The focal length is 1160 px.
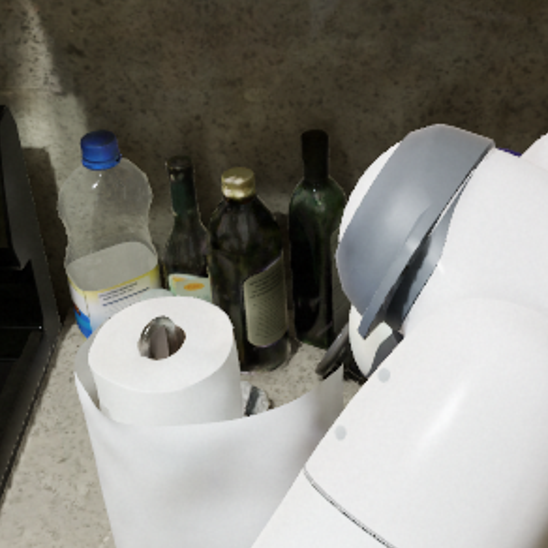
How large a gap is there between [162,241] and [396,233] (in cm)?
90.2

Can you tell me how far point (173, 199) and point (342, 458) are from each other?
0.864m

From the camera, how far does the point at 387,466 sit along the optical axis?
44.9cm

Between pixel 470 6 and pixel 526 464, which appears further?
pixel 470 6

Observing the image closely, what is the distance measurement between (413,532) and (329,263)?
875 millimetres

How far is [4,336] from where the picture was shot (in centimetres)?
136.1

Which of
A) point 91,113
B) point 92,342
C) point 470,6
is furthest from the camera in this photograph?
point 91,113

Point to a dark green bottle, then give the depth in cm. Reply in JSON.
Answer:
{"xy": [259, 306], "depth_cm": 129.2}

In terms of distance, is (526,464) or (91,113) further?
(91,113)

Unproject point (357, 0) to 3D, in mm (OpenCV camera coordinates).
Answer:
(85, -280, 1208)

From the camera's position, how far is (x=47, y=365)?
4.575ft

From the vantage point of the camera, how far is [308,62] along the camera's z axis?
125.4cm

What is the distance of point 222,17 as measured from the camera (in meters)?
1.232

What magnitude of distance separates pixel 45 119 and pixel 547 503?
98.6 centimetres

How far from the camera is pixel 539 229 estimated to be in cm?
52.4

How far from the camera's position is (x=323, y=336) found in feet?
4.495

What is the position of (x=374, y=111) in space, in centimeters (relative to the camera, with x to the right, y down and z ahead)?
(10.9, -17.7, 128.0)

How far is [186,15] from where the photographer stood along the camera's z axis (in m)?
1.235
